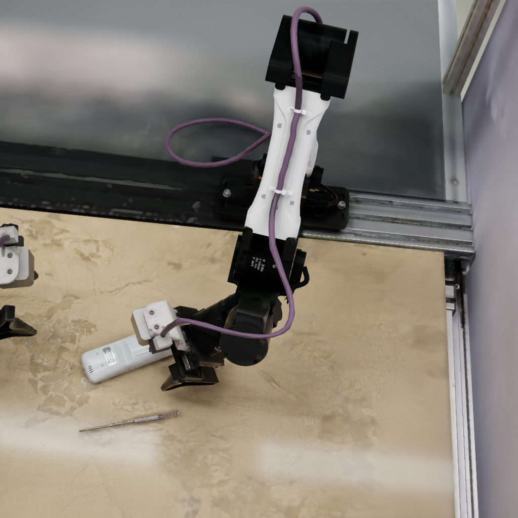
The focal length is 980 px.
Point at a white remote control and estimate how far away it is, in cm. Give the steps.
Pixel: (108, 361)
Edge pixels: (119, 339), (131, 370)
Apparent size = sqrt((131 - 119)^2 + (370 - 339)^2) = 33 px
Physical size: about 4.5 cm
Depth = focal length * physical size / apparent size = 980 * 4.5 / 33 = 133.6 cm
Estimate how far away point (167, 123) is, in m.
1.568
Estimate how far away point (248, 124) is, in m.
1.553
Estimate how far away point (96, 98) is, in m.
1.578
